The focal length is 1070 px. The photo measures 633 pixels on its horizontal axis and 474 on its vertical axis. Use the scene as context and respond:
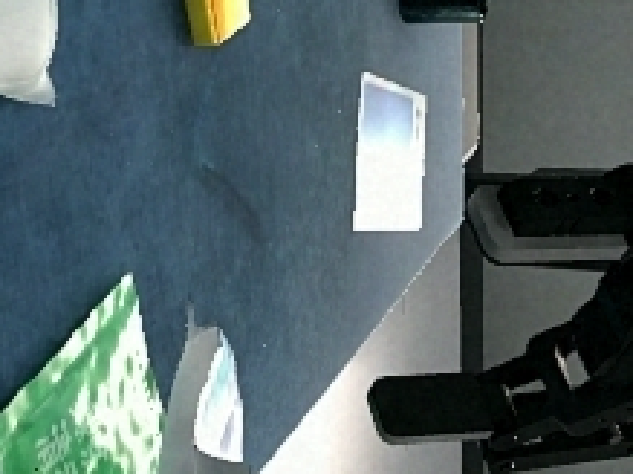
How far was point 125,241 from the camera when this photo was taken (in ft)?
1.242

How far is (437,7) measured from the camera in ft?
2.193

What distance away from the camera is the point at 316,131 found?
556mm

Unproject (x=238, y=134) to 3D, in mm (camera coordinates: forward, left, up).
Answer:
(465, 35, 44)

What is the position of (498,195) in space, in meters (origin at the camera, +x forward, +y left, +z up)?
(0.285, -0.046, 0.011)

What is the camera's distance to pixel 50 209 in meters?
0.333

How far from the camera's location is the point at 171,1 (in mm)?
401

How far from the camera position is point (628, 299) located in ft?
1.059

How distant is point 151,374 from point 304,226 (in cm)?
17.7

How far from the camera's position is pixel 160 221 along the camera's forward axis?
15.84 inches

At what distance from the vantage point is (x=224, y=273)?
45.9 centimetres
